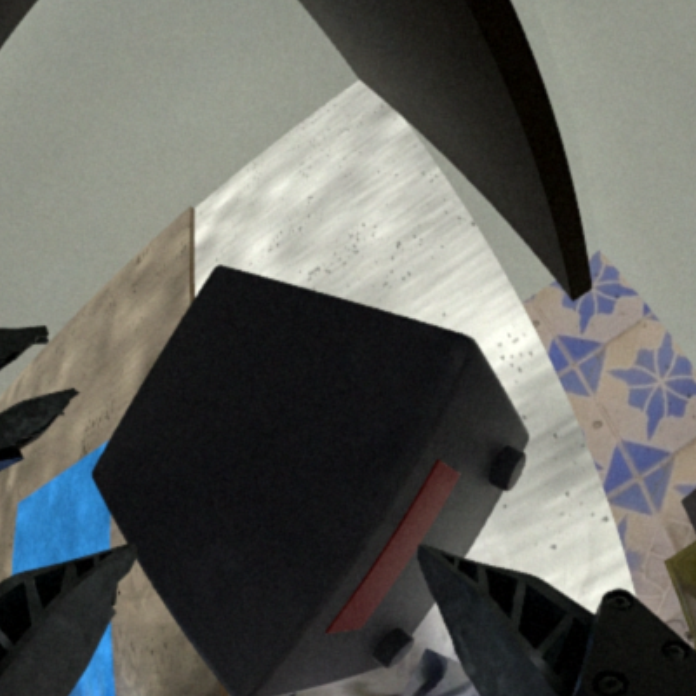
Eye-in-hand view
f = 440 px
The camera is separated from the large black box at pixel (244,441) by 0.190 metres.
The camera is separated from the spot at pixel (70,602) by 0.070 metres.
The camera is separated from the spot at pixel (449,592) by 0.098 metres.
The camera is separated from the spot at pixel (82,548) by 0.408 metres.
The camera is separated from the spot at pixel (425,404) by 0.153 metres.
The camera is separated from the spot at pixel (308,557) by 0.147 metres.
